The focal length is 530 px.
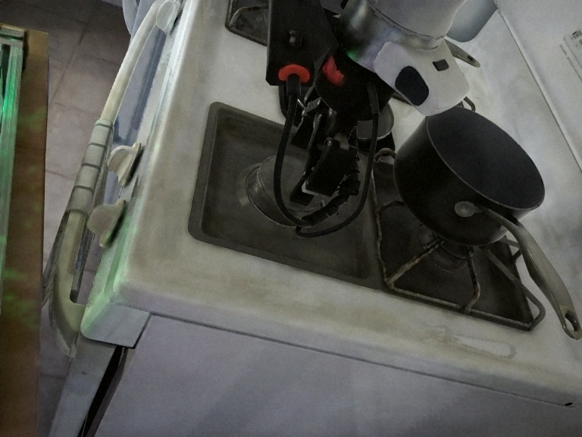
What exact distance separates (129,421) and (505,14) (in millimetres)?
914

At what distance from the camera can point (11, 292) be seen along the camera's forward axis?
52.4 cm

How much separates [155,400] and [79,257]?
0.700ft

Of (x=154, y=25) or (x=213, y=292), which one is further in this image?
(x=154, y=25)

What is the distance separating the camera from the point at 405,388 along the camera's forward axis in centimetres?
59.7

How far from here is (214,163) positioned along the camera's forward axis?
0.626 meters

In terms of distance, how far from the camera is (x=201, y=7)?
765mm

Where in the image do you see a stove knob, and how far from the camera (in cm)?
[123,161], 61.8 cm

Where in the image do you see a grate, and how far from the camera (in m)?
(530,297), 0.638 m

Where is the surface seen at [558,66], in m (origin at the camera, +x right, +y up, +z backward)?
(0.404, 0.230, -0.804)

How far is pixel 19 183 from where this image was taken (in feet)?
1.976

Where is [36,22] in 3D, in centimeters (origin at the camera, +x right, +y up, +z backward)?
(-94.6, 72.9, -198.0)

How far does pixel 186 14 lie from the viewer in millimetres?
804

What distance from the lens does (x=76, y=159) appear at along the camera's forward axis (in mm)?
1670

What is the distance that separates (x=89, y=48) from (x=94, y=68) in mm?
112

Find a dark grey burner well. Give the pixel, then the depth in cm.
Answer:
[229, 155], 64.4 cm

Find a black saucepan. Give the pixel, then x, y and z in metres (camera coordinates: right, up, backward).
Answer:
(477, 194), at (0.196, 0.025, -0.561)

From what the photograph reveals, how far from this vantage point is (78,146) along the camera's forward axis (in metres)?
1.704

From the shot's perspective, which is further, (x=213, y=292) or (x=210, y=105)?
(x=210, y=105)

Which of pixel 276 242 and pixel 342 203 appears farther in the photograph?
pixel 276 242

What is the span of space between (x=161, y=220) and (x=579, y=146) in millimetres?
560
